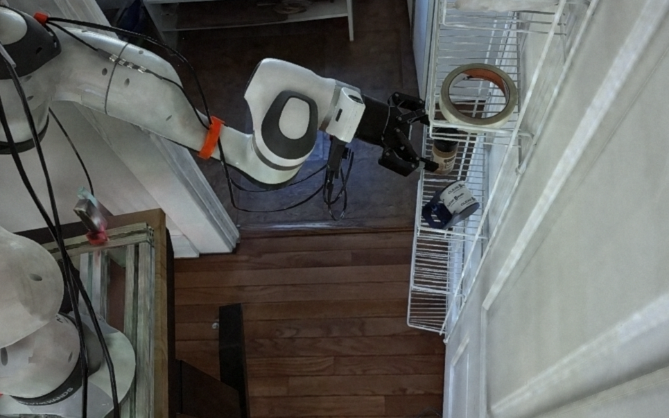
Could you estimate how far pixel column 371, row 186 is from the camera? Approximately 1.89 m
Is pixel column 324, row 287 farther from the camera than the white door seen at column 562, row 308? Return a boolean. True
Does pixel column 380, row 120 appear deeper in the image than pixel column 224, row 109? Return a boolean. False
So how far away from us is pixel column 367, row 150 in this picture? Approximately 1.95 m
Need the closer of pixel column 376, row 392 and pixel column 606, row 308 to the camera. Pixel column 606, row 308
